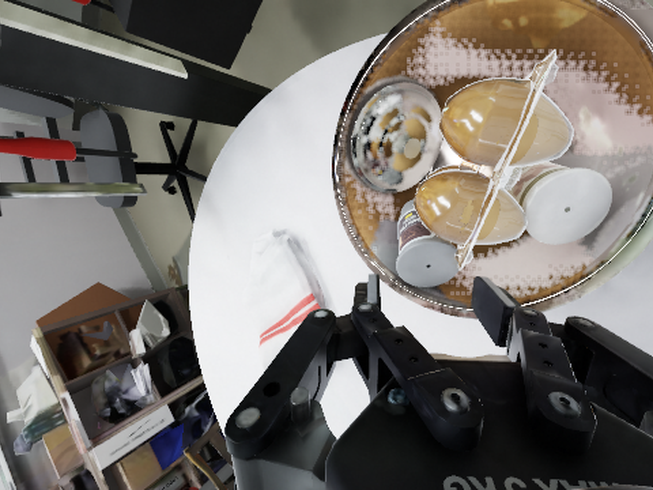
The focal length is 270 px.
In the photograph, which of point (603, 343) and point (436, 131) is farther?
point (436, 131)

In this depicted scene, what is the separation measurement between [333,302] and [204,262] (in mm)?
312

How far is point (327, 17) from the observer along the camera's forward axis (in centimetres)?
108.6

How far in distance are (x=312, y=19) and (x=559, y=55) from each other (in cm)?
129.8

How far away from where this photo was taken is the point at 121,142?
1402mm

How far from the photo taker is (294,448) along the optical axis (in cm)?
6.8

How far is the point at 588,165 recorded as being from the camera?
0.494 feet

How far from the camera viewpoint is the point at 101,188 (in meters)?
0.40

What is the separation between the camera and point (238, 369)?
21.91 inches

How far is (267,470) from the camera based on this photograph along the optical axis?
0.07 m

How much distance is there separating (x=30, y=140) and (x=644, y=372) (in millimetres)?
561

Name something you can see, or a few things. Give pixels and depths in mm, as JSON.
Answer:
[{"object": "white shaker", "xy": [587, 198], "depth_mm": 126}, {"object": "small metal lid", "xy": [402, 120], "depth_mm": 197}]

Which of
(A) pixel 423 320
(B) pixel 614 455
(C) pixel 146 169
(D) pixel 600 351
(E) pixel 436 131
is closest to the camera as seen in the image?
(B) pixel 614 455

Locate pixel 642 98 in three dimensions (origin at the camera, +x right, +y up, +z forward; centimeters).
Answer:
(15.3, 7.0, 10.6)

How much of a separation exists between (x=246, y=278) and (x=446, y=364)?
427 mm

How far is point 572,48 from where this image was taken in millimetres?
130

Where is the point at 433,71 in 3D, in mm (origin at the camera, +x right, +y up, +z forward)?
(82, 129, 190)

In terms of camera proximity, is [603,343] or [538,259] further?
[538,259]
